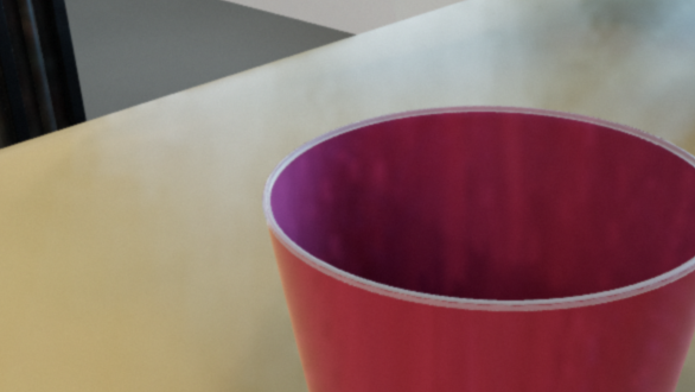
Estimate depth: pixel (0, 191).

0.362 m.

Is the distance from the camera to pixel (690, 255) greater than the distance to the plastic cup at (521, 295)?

Nope.

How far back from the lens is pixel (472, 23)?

0.583 m.

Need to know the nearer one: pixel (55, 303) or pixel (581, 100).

Pixel (55, 303).

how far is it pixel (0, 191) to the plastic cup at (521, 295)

0.254 m.

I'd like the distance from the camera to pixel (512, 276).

0.192 m.

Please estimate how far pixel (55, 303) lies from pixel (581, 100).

0.278 m.

